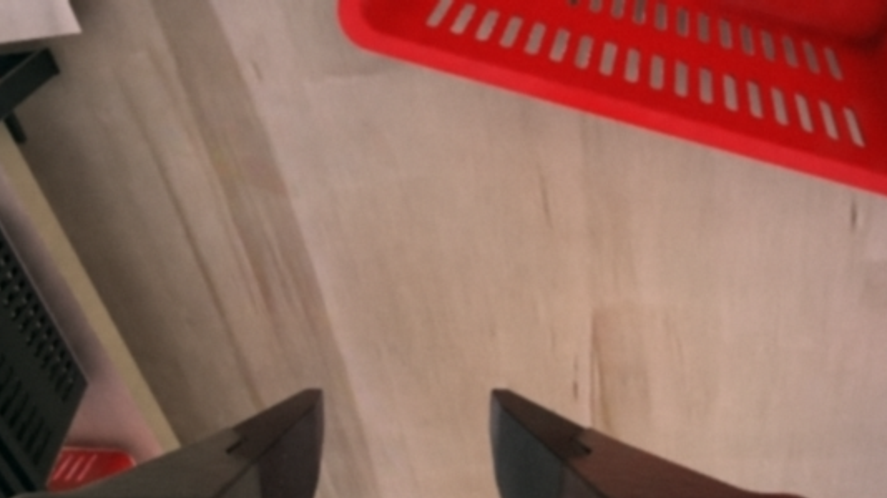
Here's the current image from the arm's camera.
1. Which way is the red basket near <854, 29>, left or right of the gripper jaws?
Right.
2. Which way is pixel <837, 201>, left or right of the gripper jaws?
Right.
3. Which way is pixel <127, 425>, left or right of the gripper jaws?
Left.
4. Along the gripper's pointing direction, would the red basket near <854, 29> lie beyond a 0.15 m advance?
No.
5. Distance the end effector must still advance to draw even with pixel <837, 201> in metres? Round it.
0.11 m.
